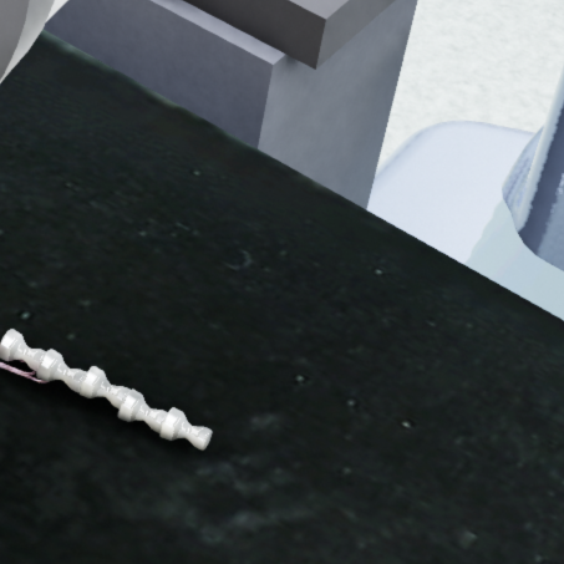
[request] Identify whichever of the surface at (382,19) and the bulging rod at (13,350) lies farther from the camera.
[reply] The surface at (382,19).
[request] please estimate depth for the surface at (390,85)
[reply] Approx. 985 millimeters.
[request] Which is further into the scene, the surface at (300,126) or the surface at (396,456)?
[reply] The surface at (300,126).
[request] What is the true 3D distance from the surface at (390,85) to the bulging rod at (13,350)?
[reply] Approx. 358 millimeters.
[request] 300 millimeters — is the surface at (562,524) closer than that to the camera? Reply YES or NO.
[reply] NO.
